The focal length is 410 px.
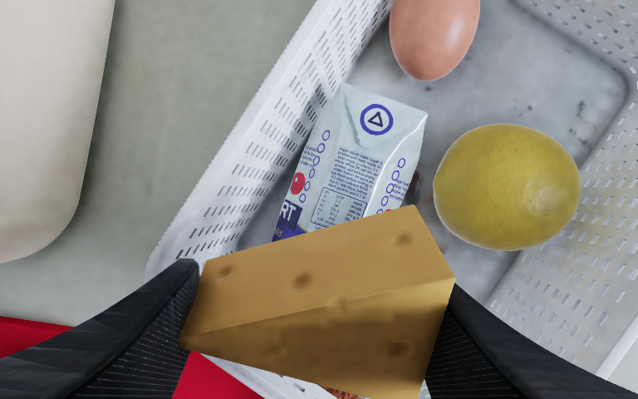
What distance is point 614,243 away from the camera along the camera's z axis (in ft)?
0.529

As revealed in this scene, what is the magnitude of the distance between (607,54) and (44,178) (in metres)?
0.284

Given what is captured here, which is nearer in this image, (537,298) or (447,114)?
(537,298)

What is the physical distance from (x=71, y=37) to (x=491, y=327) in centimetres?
21.2

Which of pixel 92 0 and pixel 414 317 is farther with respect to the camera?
pixel 92 0

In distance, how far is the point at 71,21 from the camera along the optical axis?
7.48 inches

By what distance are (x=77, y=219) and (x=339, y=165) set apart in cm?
16.2

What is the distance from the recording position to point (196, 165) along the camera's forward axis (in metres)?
0.231

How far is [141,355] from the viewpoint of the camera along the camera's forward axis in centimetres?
8.3

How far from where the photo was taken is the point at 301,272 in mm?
112

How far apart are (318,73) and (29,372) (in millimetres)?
142

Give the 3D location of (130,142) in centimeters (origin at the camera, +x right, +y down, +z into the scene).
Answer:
(-10.7, -3.2, 23.3)

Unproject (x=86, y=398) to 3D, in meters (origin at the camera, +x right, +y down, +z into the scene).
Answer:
(-0.036, 0.031, 0.063)

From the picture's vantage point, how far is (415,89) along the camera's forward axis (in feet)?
0.724

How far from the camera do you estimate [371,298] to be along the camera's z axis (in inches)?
3.88

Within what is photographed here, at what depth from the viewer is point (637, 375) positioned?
22.0cm

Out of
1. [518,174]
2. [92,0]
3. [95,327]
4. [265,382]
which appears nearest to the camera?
[95,327]
